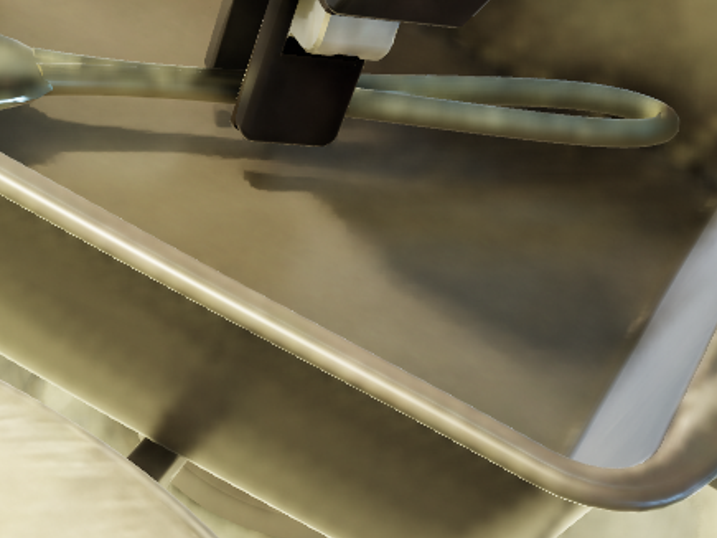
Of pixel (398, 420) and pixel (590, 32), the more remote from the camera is pixel (590, 32).
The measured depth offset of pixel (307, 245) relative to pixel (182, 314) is 8.5 cm.
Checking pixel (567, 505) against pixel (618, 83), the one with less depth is pixel (567, 505).
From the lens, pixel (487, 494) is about 26.6 cm away.
